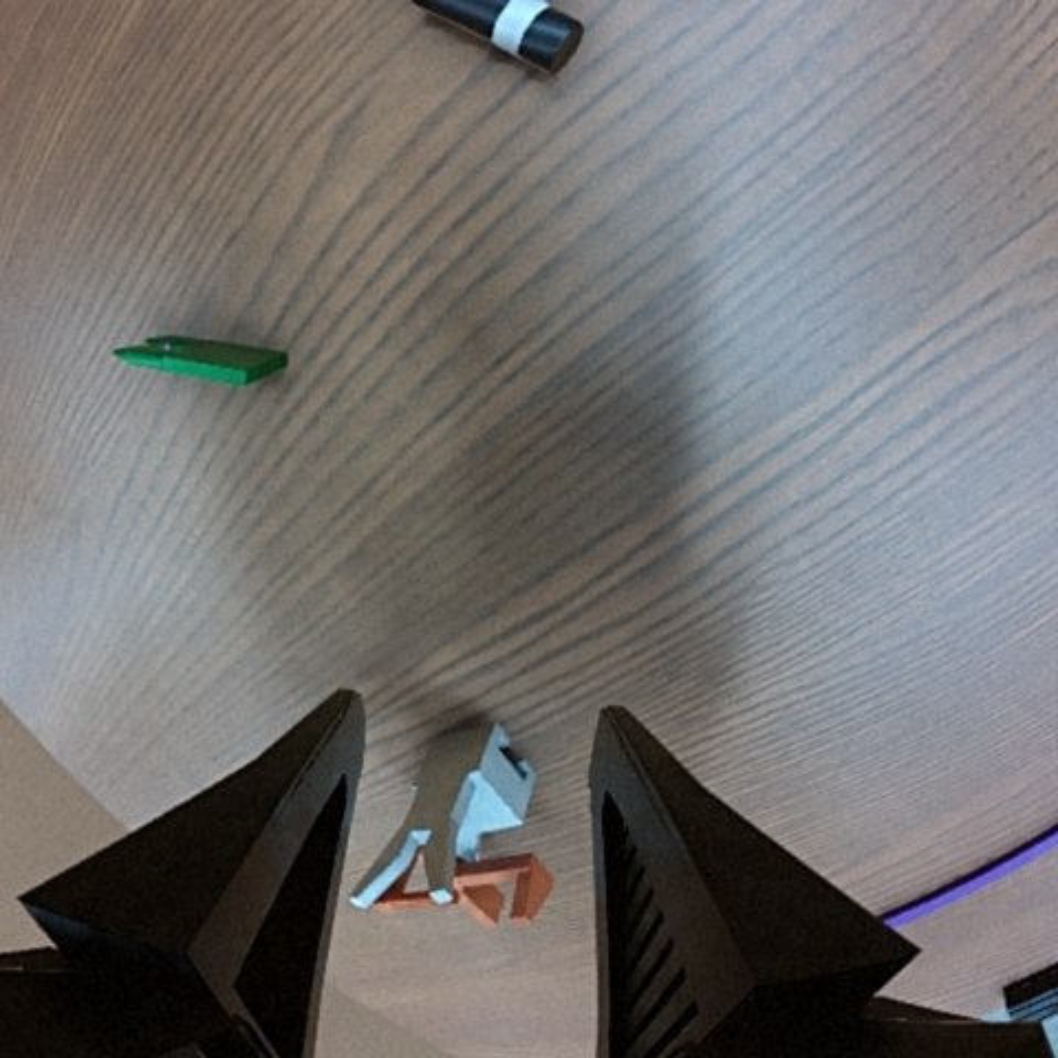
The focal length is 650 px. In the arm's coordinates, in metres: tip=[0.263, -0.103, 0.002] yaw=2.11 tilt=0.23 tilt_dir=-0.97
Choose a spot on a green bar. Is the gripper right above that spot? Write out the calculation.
Green bar: at (250, 360)
Where the gripper would land: (558, 518)
Gap right in the picture: about -0.078 m
Gap up in the picture: about 0.036 m
Picture right, in the arm's axes = (cos(yaw), sin(yaw)) = (cos(2.11), sin(2.11)) = (-0.513, 0.858)
Picture up, in the arm's axes = (-sin(yaw), cos(yaw)) = (-0.858, -0.513)
Move = gap right * picture right + gap up * picture up = -0.078 * (-0.513, 0.858) + 0.036 * (-0.858, -0.513) = (0.009, -0.085) m
Target = tip + move = (0.263, -0.103) + (0.009, -0.085) = (0.272, -0.188) m
Length of the move = sqrt(0.009^2 + (-0.085)^2) = 0.085 m
Lined up (within 0.02 m)? 0.085 >= 0.02, so no
